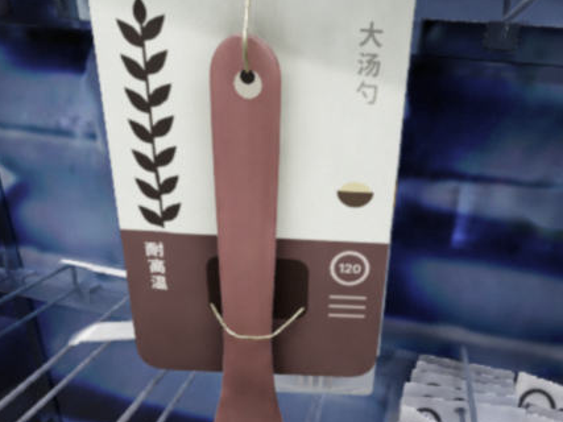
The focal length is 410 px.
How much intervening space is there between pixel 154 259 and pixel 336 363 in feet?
0.195

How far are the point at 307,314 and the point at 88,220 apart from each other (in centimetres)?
51.9

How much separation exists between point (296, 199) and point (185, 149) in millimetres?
29

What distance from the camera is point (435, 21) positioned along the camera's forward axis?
0.988 ft

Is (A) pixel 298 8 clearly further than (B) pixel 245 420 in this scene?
No

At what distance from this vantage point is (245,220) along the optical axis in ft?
0.337

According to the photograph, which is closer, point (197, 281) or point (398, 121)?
point (398, 121)

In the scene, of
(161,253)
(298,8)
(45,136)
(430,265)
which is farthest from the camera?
(45,136)

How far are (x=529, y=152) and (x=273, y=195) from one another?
1.115ft

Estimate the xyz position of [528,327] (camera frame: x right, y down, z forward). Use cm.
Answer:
(27.0, 12.6, 40.0)

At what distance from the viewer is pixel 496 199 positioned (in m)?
0.368

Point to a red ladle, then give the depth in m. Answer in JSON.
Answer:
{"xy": [282, 186], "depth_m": 0.104}

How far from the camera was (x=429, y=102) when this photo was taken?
1.188ft

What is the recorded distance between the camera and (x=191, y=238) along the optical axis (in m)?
0.113

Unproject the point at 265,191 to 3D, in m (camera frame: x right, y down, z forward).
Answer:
(-0.002, -0.005, 0.099)

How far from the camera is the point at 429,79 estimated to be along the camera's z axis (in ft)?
1.167

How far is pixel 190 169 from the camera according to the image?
0.107m

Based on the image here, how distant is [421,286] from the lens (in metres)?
0.431
